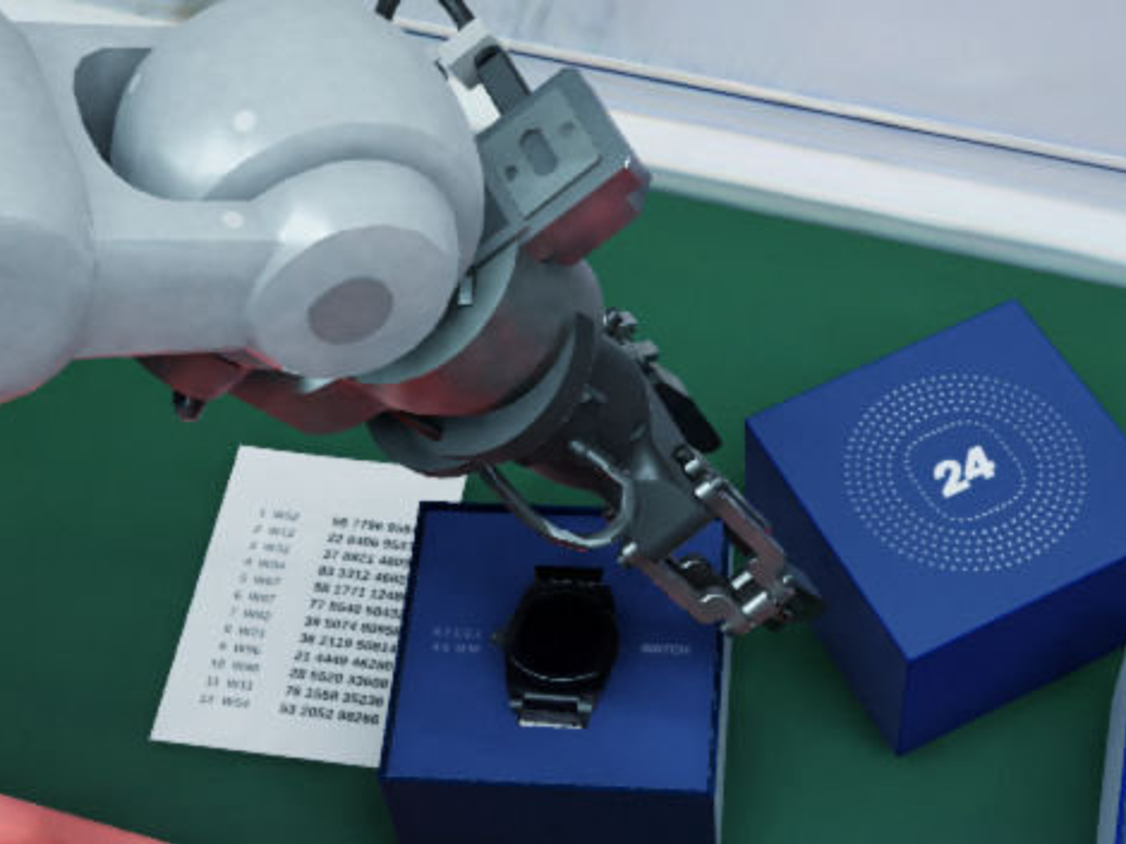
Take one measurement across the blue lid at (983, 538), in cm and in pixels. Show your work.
Physical size ≈ 14.5 cm
Edges: (891, 353), (1054, 680)
Size in the image = √((1054 - 891)² + (680 - 353)²) = 365 px
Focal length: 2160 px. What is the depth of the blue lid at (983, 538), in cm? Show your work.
Distance = focal length · physical size / size in the image = 2160 · 14.5 / 365 = 85.8 cm
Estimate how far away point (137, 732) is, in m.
0.874
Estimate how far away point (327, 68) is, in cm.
52.6
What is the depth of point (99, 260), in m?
0.501
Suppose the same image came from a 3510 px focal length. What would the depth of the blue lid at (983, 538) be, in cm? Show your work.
Distance = focal length · physical size / size in the image = 3510 · 14.5 / 365 = 139.4 cm
